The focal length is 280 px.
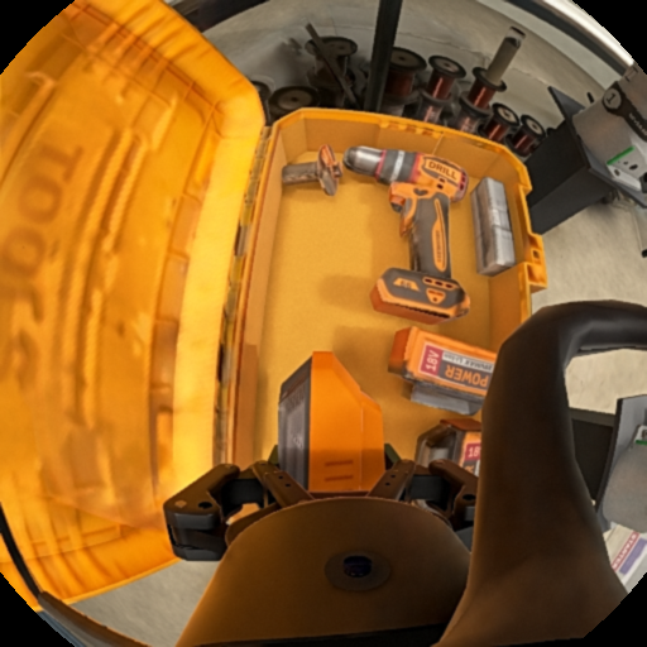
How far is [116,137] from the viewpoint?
0.147 m

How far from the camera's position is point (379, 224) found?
337 mm

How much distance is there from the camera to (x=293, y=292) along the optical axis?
327 mm

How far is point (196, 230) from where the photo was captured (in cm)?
24.3

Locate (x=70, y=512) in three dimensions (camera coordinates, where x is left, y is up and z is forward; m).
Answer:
(0.192, -0.143, 0.115)

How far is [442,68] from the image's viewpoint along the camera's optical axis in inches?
33.09

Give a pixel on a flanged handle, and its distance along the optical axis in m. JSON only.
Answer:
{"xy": [306, 173], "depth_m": 0.310}

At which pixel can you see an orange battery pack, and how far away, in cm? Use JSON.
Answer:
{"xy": [427, 359], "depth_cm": 24.7}

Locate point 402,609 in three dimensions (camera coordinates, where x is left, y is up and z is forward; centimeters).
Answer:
(-1.1, -3.9, 2.3)

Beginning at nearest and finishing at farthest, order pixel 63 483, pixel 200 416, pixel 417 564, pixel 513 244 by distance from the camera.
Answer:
pixel 417 564, pixel 63 483, pixel 200 416, pixel 513 244

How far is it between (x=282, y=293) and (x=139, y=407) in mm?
200

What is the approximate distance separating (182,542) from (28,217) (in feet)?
0.682

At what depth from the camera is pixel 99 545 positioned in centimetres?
12.6

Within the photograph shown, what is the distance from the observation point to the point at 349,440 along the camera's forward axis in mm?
146

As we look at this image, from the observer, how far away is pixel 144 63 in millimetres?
142

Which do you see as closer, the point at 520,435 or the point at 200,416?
the point at 520,435

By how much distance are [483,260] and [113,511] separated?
0.465 metres

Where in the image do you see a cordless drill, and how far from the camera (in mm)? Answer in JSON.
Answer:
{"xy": [439, 182], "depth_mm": 291}

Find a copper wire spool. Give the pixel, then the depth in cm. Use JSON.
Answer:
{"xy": [441, 82], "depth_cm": 92.2}

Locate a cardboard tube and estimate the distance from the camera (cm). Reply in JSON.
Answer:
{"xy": [498, 62], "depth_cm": 71.8}

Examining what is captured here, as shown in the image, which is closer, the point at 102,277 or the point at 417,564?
the point at 417,564

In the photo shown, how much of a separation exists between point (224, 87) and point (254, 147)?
88mm

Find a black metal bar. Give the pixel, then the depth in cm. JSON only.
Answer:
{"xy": [377, 90], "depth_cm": 69.8}
